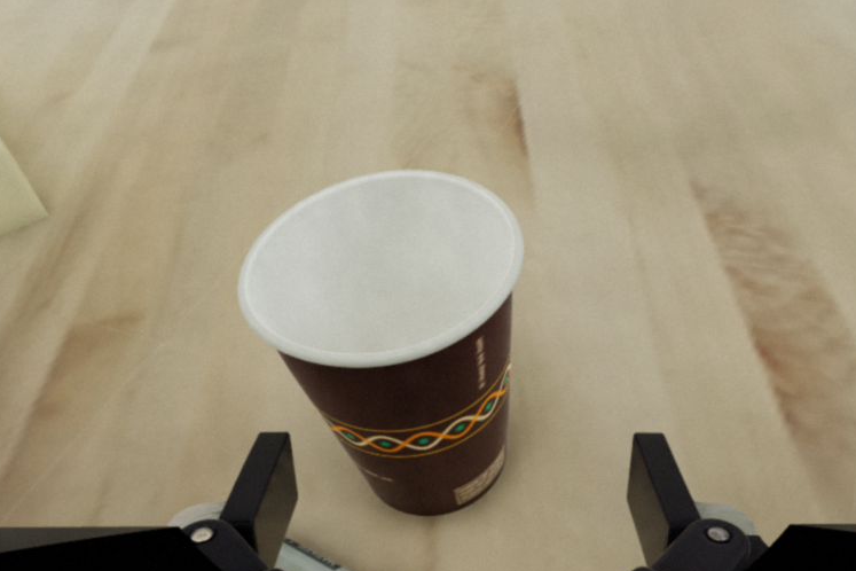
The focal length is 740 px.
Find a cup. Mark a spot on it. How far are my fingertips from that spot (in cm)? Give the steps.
Where the fingertips would meet: pixel (462, 436), depth ≈ 20.0 cm
Cup: pixel (339, 292), depth ≈ 27.7 cm
Forward = object depth − fingertip depth = 27.7 − 20.0 = 7.7 cm
Right of the fingertips ≈ -4.7 cm
Down from the fingertips ≈ -4.6 cm
Distance = √(forward² + right² + down²) = √(7.7² + (-4.7)² + (-4.6)²) = 10.1 cm
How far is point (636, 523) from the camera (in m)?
0.180
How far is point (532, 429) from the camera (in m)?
0.309
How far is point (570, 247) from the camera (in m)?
0.383
